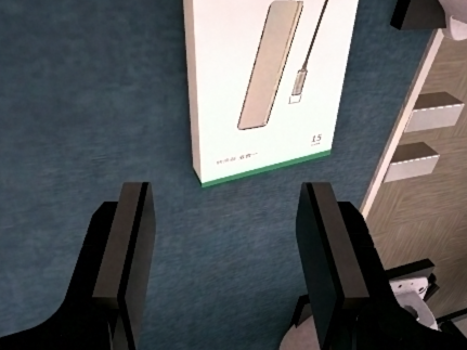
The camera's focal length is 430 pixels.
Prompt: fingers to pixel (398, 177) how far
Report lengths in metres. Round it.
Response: Around 0.44 m

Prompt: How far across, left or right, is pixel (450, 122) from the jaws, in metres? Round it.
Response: Right by 0.26 m

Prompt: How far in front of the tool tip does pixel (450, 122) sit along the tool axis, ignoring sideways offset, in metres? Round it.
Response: Around 0.32 m

